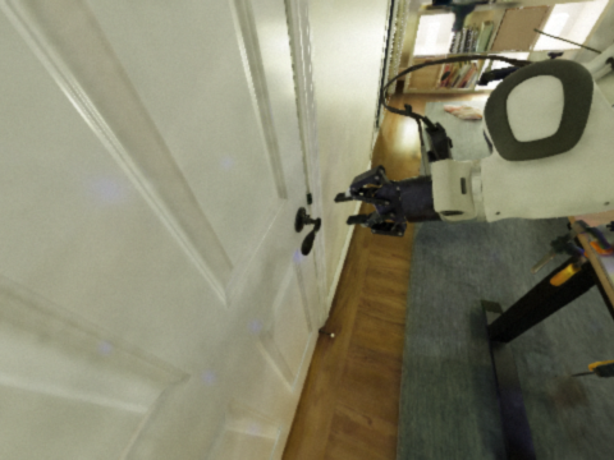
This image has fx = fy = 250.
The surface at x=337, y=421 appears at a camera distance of 108.7 centimeters.
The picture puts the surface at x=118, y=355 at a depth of 21.6 centimeters.
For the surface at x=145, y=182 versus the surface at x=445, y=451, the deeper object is the surface at x=445, y=451.
